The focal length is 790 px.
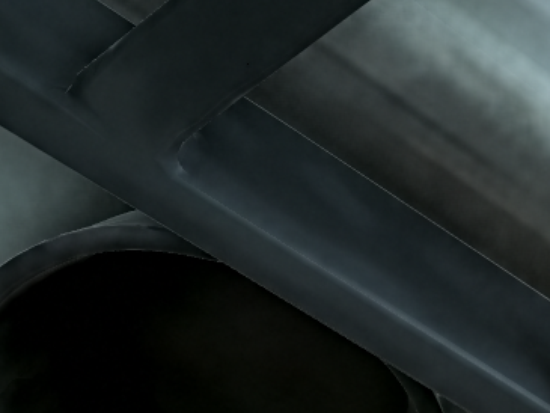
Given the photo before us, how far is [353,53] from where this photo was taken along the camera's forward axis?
116 millimetres

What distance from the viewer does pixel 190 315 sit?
0.156m

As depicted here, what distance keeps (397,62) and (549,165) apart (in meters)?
0.028

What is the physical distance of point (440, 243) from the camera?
10.6 cm

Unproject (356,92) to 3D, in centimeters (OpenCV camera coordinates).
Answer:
(1.2, -1.7, 11.9)

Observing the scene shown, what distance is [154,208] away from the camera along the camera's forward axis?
0.092 meters

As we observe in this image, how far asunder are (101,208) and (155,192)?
0.217 feet

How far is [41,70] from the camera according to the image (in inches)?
3.55

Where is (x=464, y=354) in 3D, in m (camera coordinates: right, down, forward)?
(0.023, 0.018, 0.091)

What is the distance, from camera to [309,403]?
0.159 m

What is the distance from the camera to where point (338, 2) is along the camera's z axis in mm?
74

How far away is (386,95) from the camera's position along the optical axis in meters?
0.118

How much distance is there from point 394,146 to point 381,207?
0.064 feet

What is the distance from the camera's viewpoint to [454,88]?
11.5 centimetres

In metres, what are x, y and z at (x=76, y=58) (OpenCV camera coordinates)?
(-0.022, -0.017, 0.096)

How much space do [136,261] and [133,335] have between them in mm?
19
